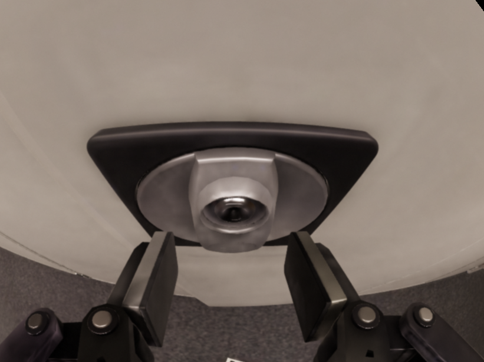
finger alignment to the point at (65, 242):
Left 30.2 cm, down 16.2 cm
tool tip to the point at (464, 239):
40.0 cm
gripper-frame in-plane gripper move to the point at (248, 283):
Right 3.0 cm, down 16.7 cm
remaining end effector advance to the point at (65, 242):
20.1 cm
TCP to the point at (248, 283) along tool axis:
13.7 cm
